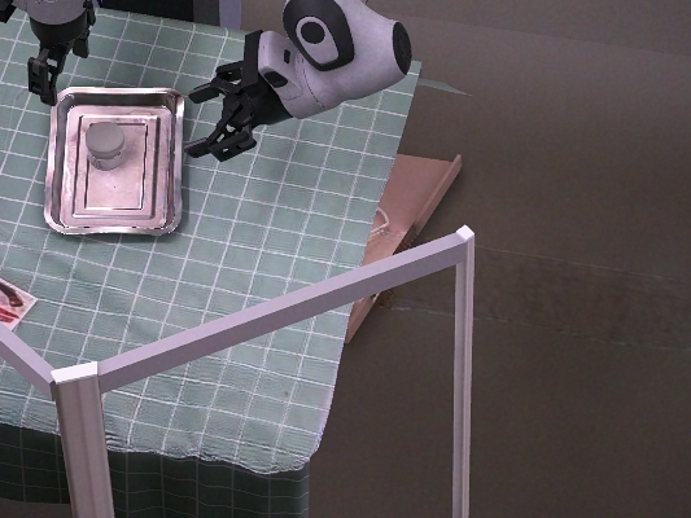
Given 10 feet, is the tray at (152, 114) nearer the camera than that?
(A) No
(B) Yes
A
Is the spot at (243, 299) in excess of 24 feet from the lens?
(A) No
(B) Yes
A
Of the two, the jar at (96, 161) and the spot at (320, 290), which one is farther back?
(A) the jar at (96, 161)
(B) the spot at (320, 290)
A
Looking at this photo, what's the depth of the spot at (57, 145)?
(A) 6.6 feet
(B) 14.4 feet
B
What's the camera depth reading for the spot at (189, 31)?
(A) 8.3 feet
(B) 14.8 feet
B
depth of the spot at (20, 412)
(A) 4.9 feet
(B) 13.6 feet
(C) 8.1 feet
B
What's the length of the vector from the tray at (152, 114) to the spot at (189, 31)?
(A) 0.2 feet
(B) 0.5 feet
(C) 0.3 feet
B
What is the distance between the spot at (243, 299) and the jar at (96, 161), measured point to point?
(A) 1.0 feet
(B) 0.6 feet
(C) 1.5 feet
A
